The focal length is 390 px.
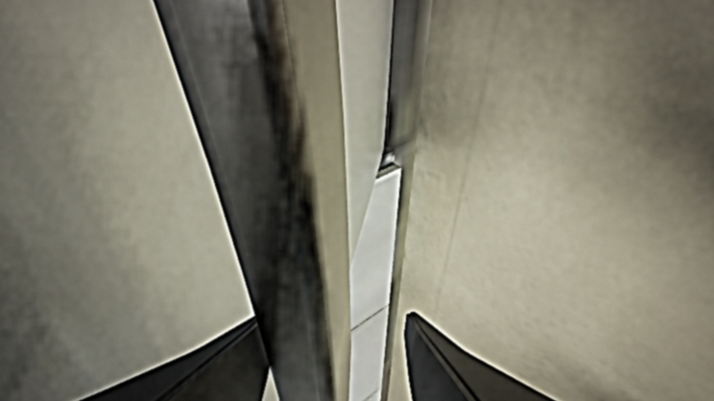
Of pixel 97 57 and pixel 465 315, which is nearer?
pixel 97 57

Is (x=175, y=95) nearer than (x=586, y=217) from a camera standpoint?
Yes

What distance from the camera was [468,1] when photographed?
25.67 inches

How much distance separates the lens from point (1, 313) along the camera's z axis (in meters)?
0.078

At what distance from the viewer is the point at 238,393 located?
0.087 m

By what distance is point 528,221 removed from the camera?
726 millimetres

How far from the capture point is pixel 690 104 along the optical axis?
47.3 centimetres

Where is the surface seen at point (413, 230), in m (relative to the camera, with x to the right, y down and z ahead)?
(0.149, 0.080, 1.027)

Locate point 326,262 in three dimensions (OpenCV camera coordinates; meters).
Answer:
(-0.006, 0.013, 0.083)

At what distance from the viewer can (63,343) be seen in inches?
3.68

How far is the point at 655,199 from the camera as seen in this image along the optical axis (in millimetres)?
542

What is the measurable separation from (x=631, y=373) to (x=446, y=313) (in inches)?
17.42

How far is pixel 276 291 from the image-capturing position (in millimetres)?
84

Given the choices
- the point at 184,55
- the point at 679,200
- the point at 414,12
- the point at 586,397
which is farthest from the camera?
the point at 586,397

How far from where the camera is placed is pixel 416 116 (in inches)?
33.07

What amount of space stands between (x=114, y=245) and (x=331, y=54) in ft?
0.264

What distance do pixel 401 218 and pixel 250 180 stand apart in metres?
0.949

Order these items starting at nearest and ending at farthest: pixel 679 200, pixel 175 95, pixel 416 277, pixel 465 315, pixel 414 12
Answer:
pixel 175 95 < pixel 679 200 < pixel 414 12 < pixel 465 315 < pixel 416 277

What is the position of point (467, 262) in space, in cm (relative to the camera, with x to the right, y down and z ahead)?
(25.9, 14.5, 90.4)

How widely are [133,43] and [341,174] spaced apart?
6.8cm

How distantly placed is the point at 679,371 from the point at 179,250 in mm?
782

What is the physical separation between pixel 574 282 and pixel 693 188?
25.9 cm
